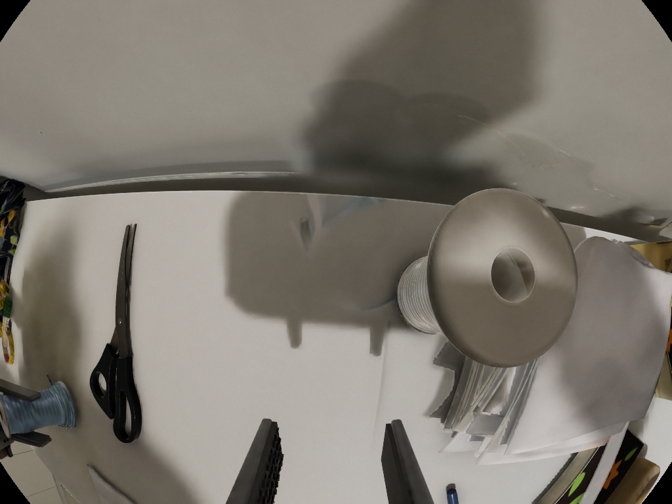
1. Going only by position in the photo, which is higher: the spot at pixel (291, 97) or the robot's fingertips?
The spot at pixel (291, 97).
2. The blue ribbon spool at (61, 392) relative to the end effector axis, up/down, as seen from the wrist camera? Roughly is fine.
0.10m down.
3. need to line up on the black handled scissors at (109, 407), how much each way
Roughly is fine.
0.22m left, then 0.08m down.
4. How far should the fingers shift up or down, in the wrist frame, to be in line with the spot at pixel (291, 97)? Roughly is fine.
0.17m up.
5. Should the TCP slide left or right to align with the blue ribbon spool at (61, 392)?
Left.
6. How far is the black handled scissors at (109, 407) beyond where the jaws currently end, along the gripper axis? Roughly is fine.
0.06m.
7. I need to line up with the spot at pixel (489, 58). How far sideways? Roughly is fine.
0.07m right.
